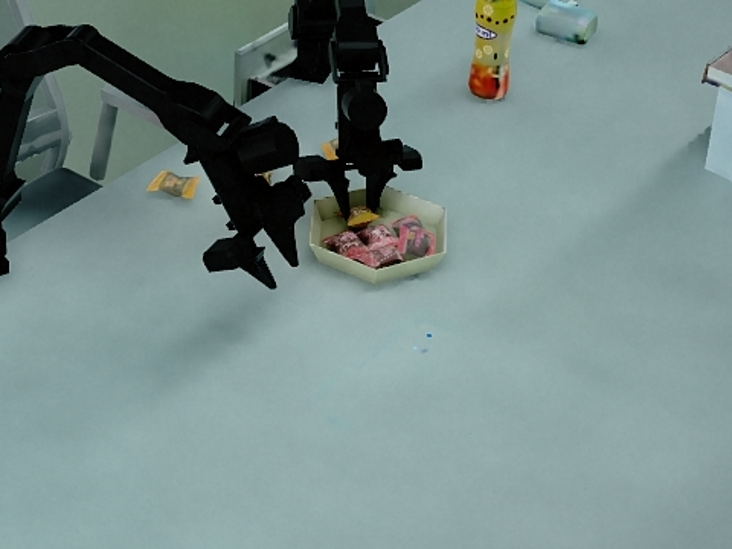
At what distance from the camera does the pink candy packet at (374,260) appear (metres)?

I'd say 3.02m.

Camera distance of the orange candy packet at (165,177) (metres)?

About 3.18m.

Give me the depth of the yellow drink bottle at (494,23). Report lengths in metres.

I'd say 3.38m.

